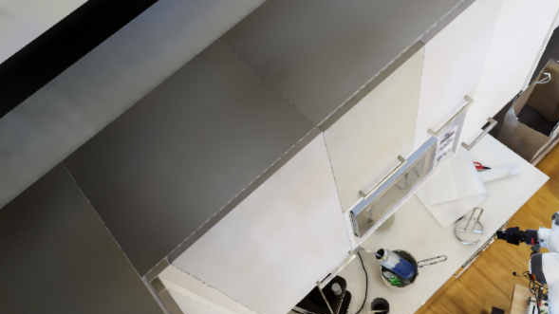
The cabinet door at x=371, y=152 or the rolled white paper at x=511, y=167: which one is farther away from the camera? rolled white paper
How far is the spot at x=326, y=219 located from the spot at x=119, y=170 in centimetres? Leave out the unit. 57.6
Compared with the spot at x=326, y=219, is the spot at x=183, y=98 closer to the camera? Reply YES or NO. YES
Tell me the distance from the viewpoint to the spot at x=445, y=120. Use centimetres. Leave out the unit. 139.7
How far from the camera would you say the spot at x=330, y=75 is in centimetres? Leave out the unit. 96.2
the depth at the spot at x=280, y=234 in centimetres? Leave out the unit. 111.1
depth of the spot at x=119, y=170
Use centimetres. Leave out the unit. 96.5
